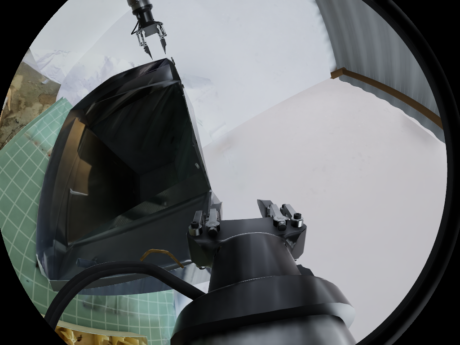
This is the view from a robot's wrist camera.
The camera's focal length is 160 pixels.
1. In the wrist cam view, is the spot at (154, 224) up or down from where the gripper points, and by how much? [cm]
down by 6.4
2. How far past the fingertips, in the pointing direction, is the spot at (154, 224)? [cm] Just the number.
4.4
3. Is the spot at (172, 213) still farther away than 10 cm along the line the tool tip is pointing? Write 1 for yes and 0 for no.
0
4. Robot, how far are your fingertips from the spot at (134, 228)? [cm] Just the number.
23.2
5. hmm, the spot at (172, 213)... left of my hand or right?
left
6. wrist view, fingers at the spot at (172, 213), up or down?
down
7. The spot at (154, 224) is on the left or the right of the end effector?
left
